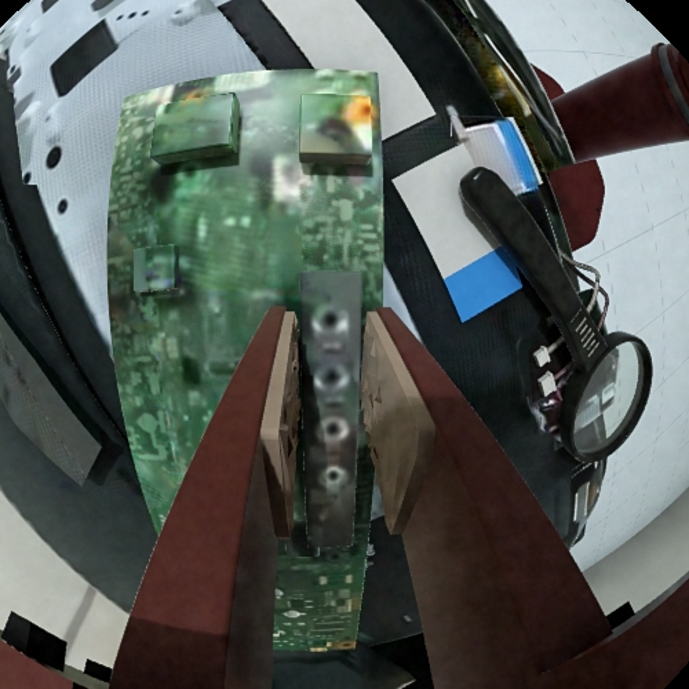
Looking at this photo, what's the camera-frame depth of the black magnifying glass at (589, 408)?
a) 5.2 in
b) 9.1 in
a) 5.2 in

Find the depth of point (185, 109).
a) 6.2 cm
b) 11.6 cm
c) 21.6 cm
a) 6.2 cm

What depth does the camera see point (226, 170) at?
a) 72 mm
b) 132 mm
a) 72 mm

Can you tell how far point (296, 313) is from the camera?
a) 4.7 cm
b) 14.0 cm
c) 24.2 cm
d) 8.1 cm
d) 8.1 cm

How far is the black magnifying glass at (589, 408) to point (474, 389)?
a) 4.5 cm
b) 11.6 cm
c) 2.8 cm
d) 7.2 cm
d) 7.2 cm

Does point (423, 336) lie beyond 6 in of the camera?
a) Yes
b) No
b) No

